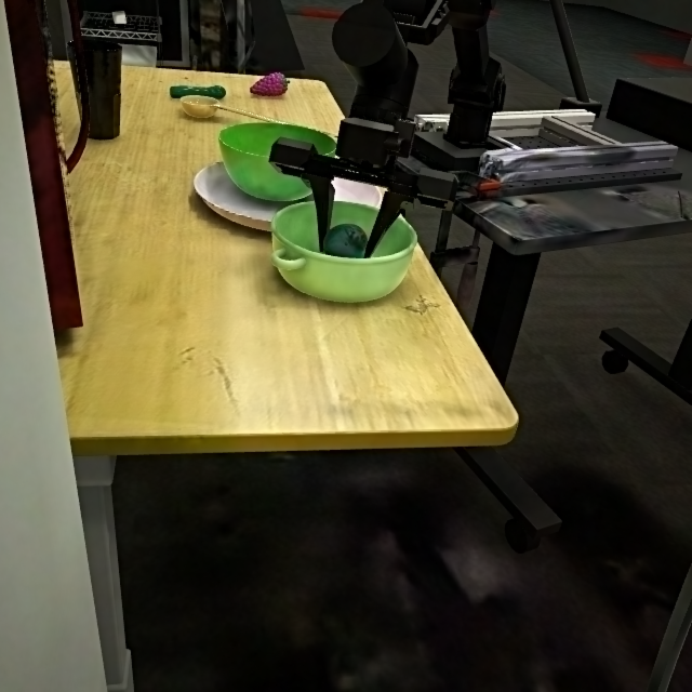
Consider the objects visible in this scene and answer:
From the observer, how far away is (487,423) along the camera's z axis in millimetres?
583

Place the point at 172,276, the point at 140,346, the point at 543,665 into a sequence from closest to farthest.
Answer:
1. the point at 140,346
2. the point at 172,276
3. the point at 543,665

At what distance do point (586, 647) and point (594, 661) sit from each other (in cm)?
3.0

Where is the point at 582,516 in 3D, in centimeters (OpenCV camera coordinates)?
(56.0, 40.3, 168.5)

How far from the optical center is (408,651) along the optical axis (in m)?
1.33

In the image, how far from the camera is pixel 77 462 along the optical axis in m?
0.55

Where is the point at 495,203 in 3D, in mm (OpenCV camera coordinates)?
(234, -222, 1112)

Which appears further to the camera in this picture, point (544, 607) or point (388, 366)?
point (544, 607)

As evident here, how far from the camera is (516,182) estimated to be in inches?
46.01

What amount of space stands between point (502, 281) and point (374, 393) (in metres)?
0.90

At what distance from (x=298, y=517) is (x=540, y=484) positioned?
2.012ft

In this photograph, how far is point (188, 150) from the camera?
1.08 m

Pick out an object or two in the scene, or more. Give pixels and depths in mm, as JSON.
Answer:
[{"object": "purple grapes", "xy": [278, 84], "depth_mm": 1394}, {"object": "beige spoon", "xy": [196, 107], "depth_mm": 1209}]

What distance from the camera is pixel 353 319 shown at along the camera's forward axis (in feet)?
2.30

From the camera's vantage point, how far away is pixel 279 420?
21.93 inches

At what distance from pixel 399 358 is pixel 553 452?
134.9 cm

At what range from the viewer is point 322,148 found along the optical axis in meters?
0.98

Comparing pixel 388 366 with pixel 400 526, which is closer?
pixel 388 366
